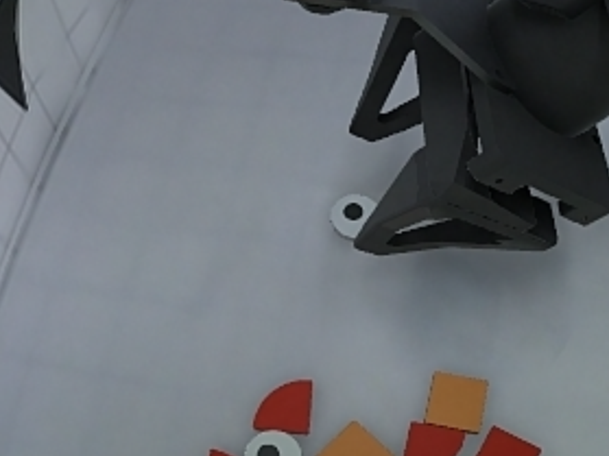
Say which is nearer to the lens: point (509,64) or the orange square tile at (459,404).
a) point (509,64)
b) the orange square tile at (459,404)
a)
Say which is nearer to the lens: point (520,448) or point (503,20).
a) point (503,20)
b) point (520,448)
a)
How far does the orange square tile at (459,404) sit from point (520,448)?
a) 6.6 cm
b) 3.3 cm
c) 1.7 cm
b)
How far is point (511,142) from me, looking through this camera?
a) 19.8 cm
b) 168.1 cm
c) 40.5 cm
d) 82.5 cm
a)
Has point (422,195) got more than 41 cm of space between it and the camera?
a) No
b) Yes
a)
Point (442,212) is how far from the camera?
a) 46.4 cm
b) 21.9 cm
b)
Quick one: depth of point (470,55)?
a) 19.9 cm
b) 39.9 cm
a)
